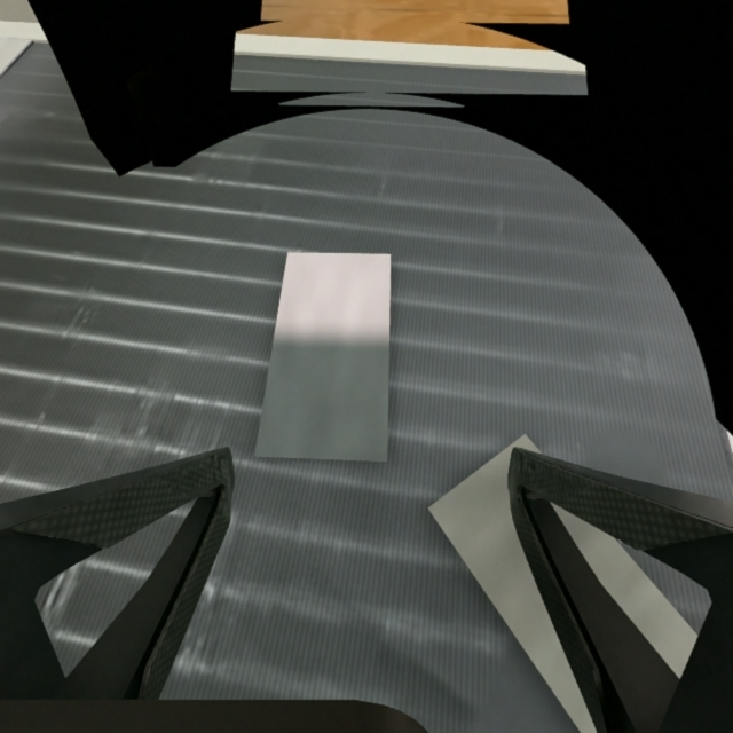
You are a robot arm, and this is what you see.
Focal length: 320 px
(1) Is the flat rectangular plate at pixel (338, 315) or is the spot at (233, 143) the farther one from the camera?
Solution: The spot at (233, 143).
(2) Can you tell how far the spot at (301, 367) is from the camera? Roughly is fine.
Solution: 6 inches.
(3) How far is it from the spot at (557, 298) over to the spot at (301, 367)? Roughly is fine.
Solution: 5 inches.
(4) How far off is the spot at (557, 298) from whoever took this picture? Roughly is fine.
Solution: 6 inches.
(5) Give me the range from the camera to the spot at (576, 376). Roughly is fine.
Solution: 6 inches.
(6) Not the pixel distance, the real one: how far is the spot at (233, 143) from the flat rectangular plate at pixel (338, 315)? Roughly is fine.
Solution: 6 inches.
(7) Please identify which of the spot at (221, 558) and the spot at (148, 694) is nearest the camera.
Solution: The spot at (148, 694).
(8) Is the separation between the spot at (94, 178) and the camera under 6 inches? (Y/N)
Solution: N.
